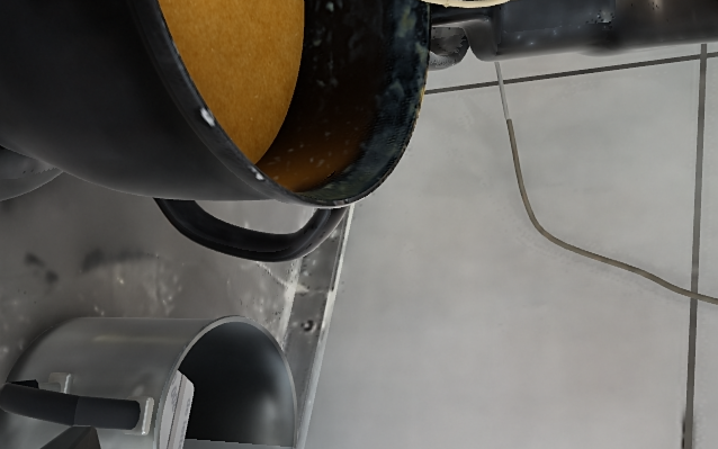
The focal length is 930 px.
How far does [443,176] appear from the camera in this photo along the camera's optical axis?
75.3cm

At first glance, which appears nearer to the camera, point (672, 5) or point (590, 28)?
point (672, 5)

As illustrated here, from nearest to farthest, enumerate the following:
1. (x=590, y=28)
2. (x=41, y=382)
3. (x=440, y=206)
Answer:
(x=41, y=382) → (x=590, y=28) → (x=440, y=206)

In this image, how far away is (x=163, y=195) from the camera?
39.3cm

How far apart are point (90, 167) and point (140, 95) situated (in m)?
0.066

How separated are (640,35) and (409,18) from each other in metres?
0.122

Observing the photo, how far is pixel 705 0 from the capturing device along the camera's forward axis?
0.410 meters

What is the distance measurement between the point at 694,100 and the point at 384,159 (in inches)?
13.46

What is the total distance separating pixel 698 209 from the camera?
63.9cm

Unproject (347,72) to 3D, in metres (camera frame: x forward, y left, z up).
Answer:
(0.485, 0.006, 0.079)

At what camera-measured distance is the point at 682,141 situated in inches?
26.33

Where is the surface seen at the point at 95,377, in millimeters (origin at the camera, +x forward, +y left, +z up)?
(469, 134, -78)

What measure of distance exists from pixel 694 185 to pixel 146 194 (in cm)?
41.1

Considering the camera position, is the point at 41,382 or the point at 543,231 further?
the point at 543,231

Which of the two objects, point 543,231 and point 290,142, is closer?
point 290,142

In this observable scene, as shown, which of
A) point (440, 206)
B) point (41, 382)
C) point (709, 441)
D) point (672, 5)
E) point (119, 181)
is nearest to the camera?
point (119, 181)

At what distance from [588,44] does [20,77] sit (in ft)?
1.061

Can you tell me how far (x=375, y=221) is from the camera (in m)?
0.764

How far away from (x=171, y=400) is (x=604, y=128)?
39.5cm

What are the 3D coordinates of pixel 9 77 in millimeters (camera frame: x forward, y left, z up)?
(344, 130, 55)

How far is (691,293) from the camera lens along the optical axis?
577 millimetres

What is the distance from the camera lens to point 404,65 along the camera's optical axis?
0.472m

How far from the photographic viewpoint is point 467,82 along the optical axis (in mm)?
787
